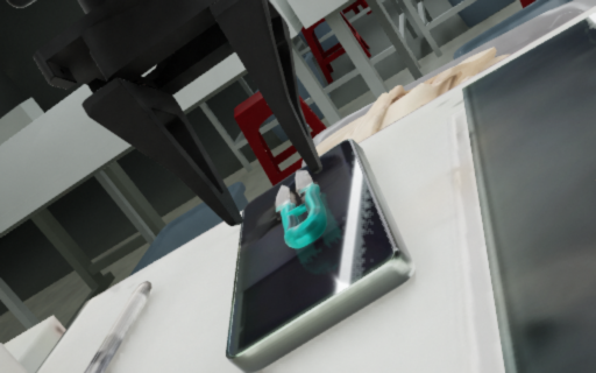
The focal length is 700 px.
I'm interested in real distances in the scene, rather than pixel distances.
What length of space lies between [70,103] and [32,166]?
217mm

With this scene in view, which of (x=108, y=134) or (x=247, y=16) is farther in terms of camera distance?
(x=108, y=134)

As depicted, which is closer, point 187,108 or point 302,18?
point 302,18

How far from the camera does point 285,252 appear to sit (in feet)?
0.995

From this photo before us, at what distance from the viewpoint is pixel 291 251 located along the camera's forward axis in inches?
11.82

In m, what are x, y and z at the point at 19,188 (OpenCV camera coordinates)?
(-0.735, 0.005, 1.850)

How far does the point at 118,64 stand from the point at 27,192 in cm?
170.1

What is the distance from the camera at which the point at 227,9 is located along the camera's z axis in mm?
272

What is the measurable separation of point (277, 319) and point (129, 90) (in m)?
0.110

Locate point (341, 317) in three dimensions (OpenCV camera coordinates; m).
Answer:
(0.015, 0.045, 0.242)

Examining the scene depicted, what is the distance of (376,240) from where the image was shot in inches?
10.14

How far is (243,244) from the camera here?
347mm

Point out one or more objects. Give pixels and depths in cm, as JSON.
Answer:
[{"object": "clear pen", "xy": [101, 363], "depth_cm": 34.6}, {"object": "teal thread snips", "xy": [316, 206], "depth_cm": 29.7}]

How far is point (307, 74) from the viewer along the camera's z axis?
1.672 m

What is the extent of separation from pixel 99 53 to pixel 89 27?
0.44 inches

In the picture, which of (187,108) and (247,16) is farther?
(187,108)

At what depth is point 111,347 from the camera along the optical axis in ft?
1.173

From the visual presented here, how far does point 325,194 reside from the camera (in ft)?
1.101
